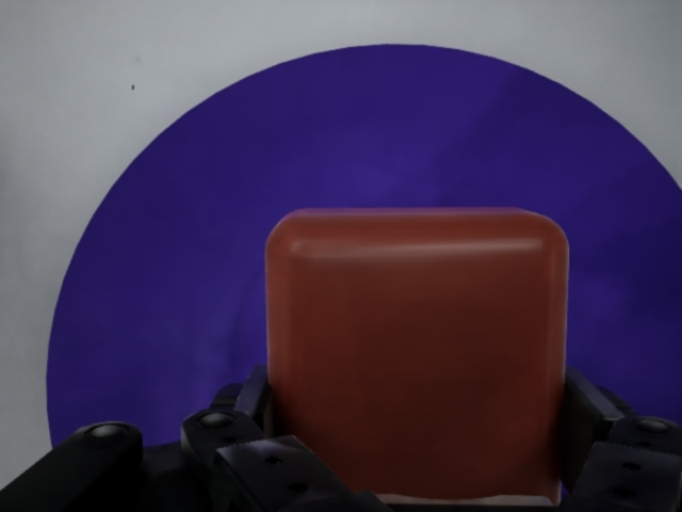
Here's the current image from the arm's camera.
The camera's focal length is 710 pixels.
does the camera sit more than 30 centimeters from point (x=76, y=452) Answer: no
Point (x=445, y=213) or point (x=303, y=16): which one is nearer the camera? Answer: point (x=445, y=213)
Check if point (x=386, y=227) is closer to camera than point (x=132, y=344). Answer: yes
